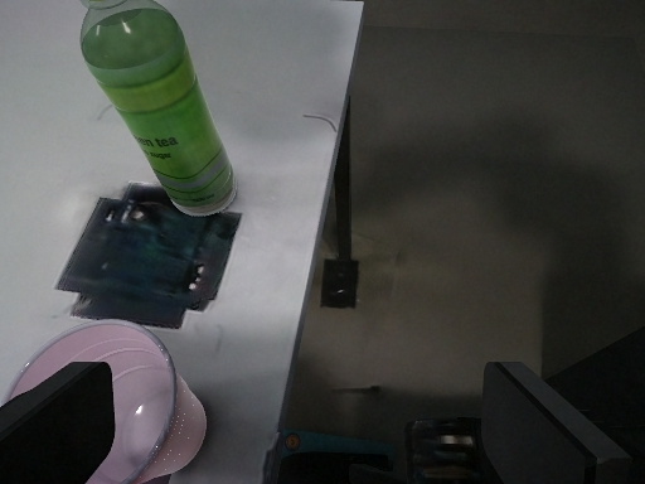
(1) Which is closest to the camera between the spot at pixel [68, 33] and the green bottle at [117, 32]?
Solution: The green bottle at [117, 32].
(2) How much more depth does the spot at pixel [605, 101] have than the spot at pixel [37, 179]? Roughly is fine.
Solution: Approx. 103 cm.
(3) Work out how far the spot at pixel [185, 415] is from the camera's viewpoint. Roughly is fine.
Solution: Approx. 25 cm.
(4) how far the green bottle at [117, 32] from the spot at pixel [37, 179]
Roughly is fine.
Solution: Approx. 27 cm.
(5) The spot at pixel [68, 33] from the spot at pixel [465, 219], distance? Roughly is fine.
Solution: Approx. 106 cm.
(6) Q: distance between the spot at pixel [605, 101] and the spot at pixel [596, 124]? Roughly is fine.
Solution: Approx. 12 cm.
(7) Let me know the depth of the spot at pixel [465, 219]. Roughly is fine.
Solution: Approx. 127 cm.
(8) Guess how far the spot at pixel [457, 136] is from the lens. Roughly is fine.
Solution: Approx. 143 cm.
